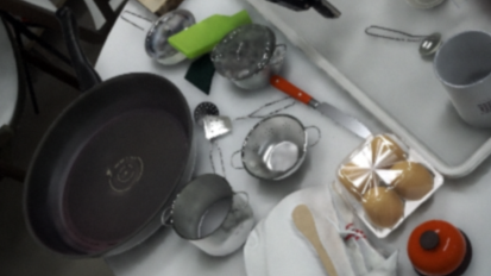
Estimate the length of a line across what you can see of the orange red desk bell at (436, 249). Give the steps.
Actual size ≈ 7.2 cm
Opposite edges: (406, 249), (471, 249)
Size in pixels = 471 - 406 = 65 px
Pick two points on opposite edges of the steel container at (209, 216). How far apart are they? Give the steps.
Actual size ≈ 9.1 cm
Opposite edges: (192, 243), (231, 186)
Size in pixels = √((231 - 192)² + (243 - 186)²) = 69 px
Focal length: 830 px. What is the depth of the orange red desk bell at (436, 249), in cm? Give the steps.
Depth = focal length · actual size / size in pixels = 830 · 7.2 / 65 = 91.9 cm
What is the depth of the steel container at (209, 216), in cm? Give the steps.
Depth = focal length · actual size / size in pixels = 830 · 9.1 / 69 = 109.5 cm
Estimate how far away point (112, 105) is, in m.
1.36
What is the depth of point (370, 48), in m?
1.16
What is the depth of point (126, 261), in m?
1.20
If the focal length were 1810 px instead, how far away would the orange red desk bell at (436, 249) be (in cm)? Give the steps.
Depth = focal length · actual size / size in pixels = 1810 · 7.2 / 65 = 200.5 cm
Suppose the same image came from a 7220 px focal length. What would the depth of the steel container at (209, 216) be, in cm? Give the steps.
Depth = focal length · actual size / size in pixels = 7220 · 9.1 / 69 = 952.2 cm
